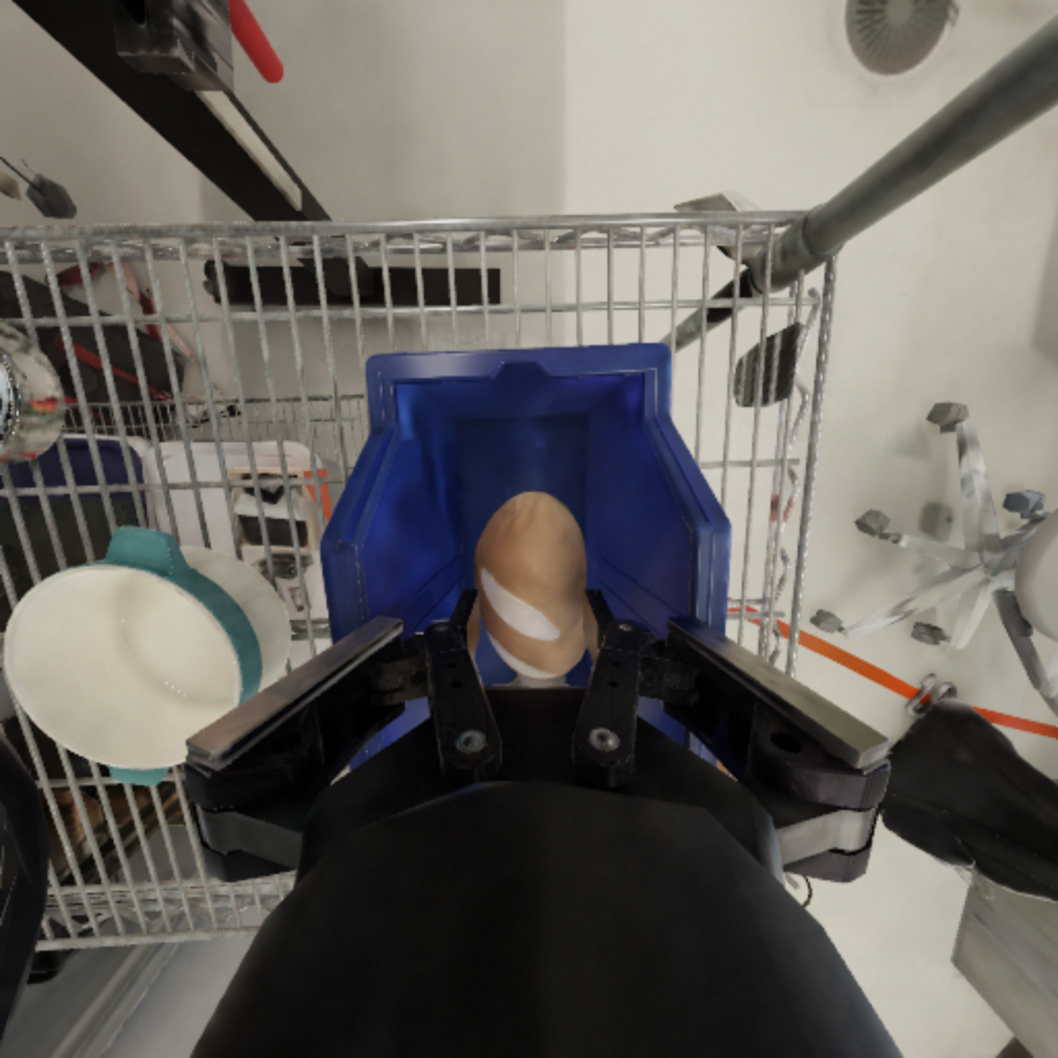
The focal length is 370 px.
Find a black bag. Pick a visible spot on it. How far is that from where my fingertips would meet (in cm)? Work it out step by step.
Where the fingertips would meet: pixel (531, 610), depth ≈ 17.4 cm
Black bag: pixel (957, 792), depth ≈ 98.7 cm
Forward = object depth − fingertip depth = 98.7 − 17.4 = 81.3 cm
Right of the fingertips ≈ 114.7 cm
Down from the fingertips ≈ 66.8 cm
Total distance = √(forward² + right² + down²) = √(81.3² + 114.7² + 66.8²) = 155.7 cm
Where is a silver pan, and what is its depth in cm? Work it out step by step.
Position in the image: (46, 391)
Edge pixels: (33, 343), (33, 458)
Size in the image = 458 − 343 = 115 px
True size ≈ 6.9 cm
Distance = focal length × true size / size in the image = 370 × 6.9 / 115 = 22.2 cm
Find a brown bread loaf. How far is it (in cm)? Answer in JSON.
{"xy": [530, 538], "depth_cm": 16.2}
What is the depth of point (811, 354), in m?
0.922
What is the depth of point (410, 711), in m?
0.171
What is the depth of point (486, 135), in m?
0.812
